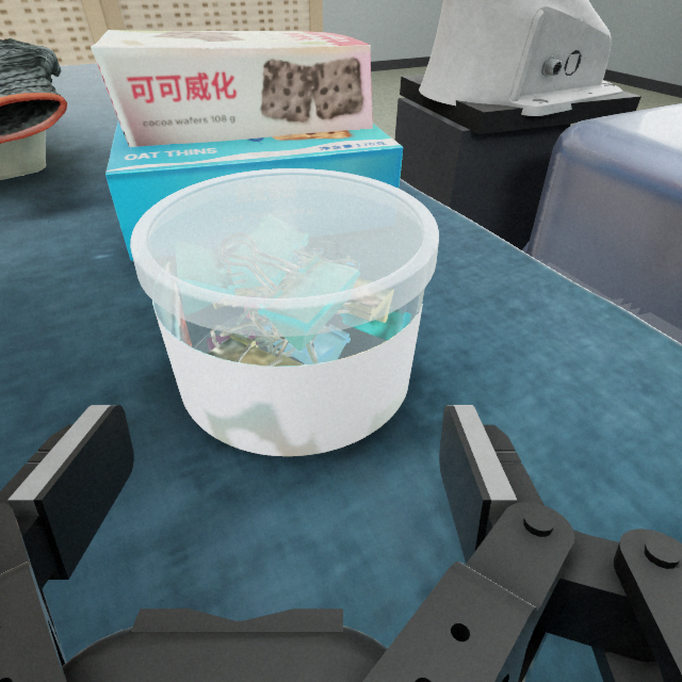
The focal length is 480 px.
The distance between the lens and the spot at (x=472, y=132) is 19.2 inches.
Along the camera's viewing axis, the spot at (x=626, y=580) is 3.1 inches out.
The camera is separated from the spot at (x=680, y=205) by 13.7 inches.
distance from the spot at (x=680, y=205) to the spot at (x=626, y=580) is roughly 14.2 inches
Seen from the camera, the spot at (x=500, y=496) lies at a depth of 3.7 inches.
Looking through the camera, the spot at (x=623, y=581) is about 3.1 inches away.
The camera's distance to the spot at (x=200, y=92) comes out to 10.4 inches.
